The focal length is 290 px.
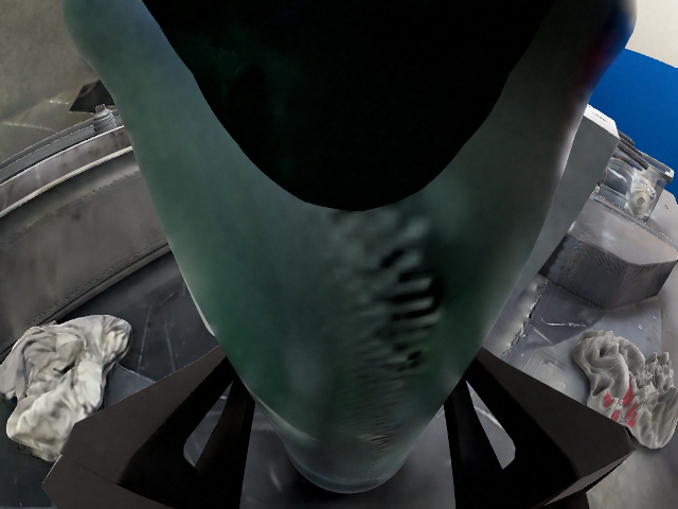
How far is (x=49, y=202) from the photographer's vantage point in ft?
0.559

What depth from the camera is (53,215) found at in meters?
0.178

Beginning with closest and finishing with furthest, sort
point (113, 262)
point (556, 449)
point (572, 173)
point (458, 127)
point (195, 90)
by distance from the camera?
point (195, 90) → point (556, 449) → point (458, 127) → point (572, 173) → point (113, 262)

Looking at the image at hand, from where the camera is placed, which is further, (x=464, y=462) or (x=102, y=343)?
(x=102, y=343)

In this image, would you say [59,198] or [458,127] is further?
[59,198]

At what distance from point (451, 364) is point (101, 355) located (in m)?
0.250

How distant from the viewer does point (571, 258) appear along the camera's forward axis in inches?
8.87

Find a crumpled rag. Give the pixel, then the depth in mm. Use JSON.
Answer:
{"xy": [628, 403], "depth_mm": 119}

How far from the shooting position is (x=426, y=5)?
0.051 m

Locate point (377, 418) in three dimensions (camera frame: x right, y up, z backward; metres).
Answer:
(0.006, -0.027, -0.043)

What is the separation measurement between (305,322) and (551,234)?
14.9 cm

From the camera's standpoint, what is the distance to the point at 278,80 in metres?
0.062

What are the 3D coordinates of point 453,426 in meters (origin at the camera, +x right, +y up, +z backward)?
(0.039, -0.058, -0.082)

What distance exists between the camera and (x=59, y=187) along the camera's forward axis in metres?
0.175

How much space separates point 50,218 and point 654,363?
530 mm

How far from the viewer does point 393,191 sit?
0.271ft

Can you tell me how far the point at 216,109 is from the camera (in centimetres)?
5.4

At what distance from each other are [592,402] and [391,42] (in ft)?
0.798
